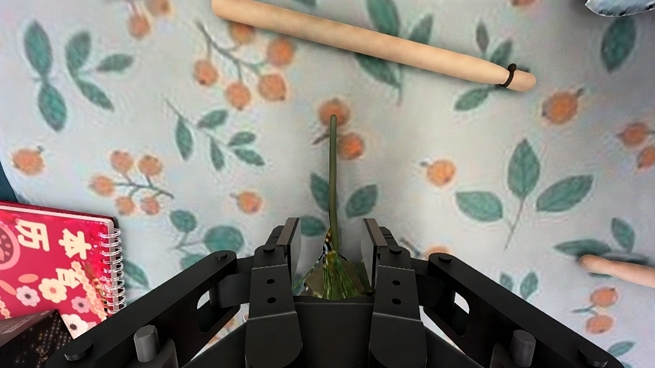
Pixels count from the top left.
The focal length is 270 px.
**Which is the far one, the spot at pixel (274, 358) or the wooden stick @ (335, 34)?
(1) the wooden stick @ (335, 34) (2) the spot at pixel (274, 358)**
(1)

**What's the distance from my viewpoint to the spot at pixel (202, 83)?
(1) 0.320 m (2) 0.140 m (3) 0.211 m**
(3)

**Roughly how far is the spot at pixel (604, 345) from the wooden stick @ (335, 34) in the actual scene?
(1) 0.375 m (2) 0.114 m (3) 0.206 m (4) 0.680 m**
(1)

